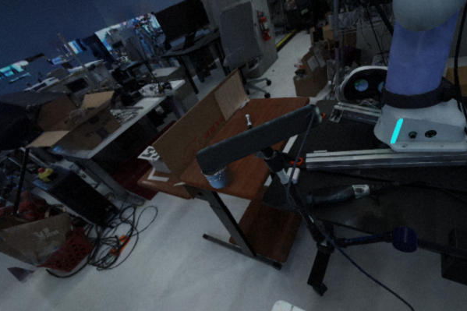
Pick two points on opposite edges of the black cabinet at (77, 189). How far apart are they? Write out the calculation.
Physical span ≈ 26.1 cm
Opposite edges: (66, 206), (84, 180)
Apparent span = √((84 − 66)² + (206 − 180)²) = 32 px
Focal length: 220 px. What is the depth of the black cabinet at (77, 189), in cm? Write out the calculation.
Depth = focal length × physical span ÷ apparent span = 220 × 26.1 ÷ 32 = 179.4 cm
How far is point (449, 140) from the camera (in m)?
0.528
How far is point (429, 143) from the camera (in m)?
0.546
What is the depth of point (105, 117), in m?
1.652
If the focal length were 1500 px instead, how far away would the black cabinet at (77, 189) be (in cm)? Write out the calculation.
Depth = focal length × physical span ÷ apparent span = 1500 × 26.1 ÷ 32 = 1223.4 cm
